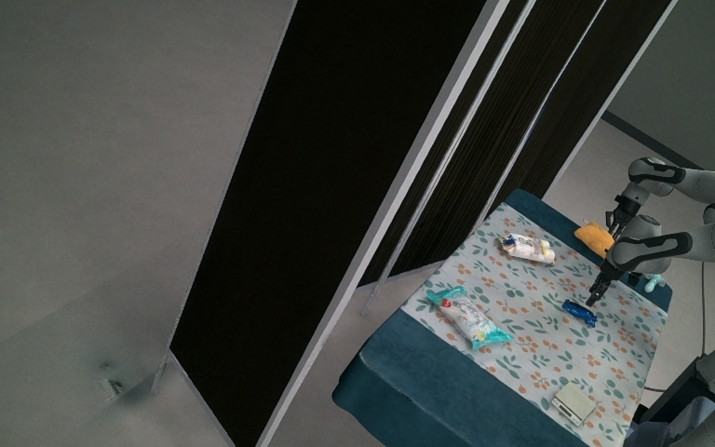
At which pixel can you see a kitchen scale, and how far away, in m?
[578,411], 2.211 m

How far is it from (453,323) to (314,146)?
0.737 m

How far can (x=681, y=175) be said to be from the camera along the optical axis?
2.734 m

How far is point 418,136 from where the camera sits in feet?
5.398

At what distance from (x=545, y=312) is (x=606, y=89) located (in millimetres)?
1349

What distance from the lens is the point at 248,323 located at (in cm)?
219.4

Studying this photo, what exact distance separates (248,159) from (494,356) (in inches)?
35.02

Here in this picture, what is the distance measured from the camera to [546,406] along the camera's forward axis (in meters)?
2.201

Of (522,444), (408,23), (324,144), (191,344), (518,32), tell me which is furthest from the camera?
(518,32)

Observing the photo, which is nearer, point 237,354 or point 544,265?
point 237,354

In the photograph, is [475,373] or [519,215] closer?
[475,373]

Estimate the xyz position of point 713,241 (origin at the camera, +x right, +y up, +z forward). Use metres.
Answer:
(0.938, -0.048, 2.109)

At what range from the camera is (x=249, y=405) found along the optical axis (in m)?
2.249

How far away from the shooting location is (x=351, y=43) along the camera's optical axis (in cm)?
175.9

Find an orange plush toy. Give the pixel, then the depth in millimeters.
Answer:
(599, 245), 2930 millimeters

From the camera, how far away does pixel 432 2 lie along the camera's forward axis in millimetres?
1581

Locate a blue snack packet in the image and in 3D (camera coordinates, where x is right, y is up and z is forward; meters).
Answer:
[584,312], at (0.736, -0.289, 2.598)

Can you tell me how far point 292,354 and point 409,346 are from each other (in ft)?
1.061

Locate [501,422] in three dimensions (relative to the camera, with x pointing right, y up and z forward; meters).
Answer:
(0.374, -0.517, 2.082)

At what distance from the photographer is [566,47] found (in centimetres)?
300.5
